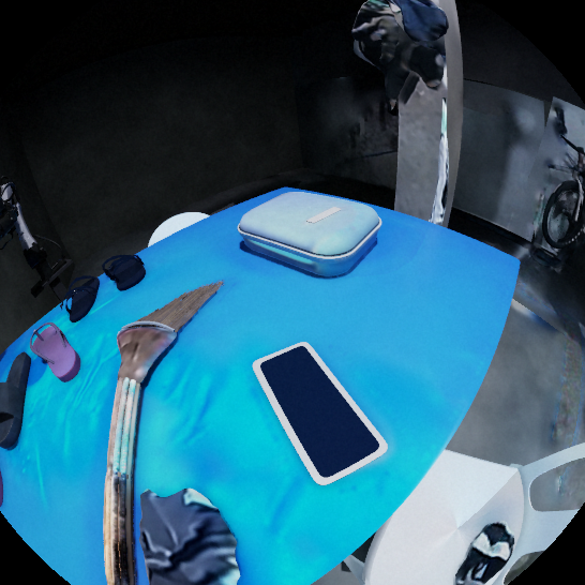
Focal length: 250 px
- Please compute the straight-line distance between the smartphone at (296, 391) and the pale blue hard case at (326, 243). I need it in metres.
= 0.237
- Give me the range from the camera to the dark navy strap sandal at (81, 306). I need it in metres.
= 0.445
- If you measured straight from the purple flip flop at (63, 354) to the dark navy strap sandal at (81, 306) with a ruler, what would you get (metres)?
= 0.164
- quick check: pixel (413, 495) or the hand broom at (133, 341) closer to cam?
= hand broom at (133, 341)
- Can you tell how far the purple flip flop at (63, 354) is from the camera (metres)?
= 0.322
- Find the depth of the dark gray slide sandal at (24, 361). I need it in metres.
= 0.300
